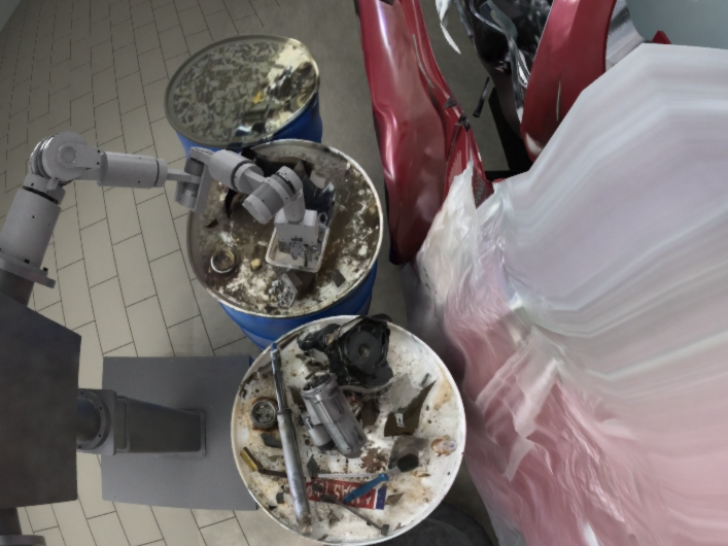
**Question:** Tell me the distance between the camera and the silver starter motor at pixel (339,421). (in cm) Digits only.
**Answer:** 97.9

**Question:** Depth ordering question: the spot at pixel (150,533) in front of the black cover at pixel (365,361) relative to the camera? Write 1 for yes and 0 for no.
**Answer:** 0

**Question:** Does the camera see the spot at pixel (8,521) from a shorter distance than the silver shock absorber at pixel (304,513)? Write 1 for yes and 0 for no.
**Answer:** 1

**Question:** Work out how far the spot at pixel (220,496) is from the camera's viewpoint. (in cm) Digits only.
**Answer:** 138.3

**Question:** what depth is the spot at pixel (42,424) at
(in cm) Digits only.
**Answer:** 57.7

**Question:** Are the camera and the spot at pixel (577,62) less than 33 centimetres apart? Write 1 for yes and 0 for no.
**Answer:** 0

